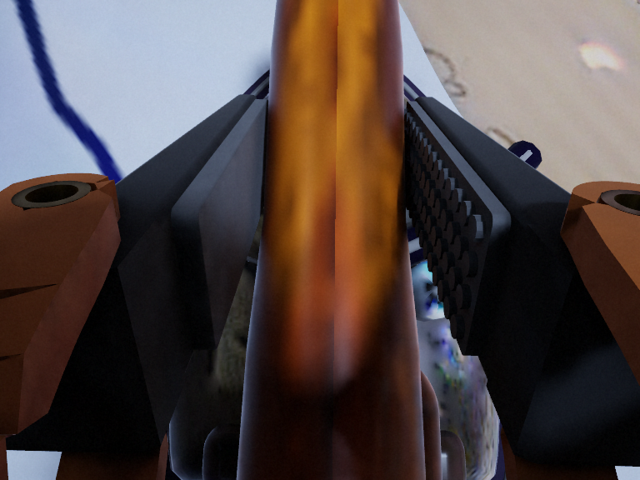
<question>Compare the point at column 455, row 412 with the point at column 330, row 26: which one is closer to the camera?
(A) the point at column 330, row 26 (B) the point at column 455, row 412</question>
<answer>(A)</answer>
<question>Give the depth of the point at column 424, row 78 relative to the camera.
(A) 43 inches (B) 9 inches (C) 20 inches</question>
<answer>(B)</answer>
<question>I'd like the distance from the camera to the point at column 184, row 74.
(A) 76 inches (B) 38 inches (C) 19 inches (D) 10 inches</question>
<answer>(D)</answer>
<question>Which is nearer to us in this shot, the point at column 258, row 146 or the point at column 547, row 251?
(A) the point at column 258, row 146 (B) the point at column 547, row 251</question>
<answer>(B)</answer>
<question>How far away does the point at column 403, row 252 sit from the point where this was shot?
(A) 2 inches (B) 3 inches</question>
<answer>(B)</answer>
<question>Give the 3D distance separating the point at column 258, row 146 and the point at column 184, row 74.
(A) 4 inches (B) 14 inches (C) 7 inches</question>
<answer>(C)</answer>
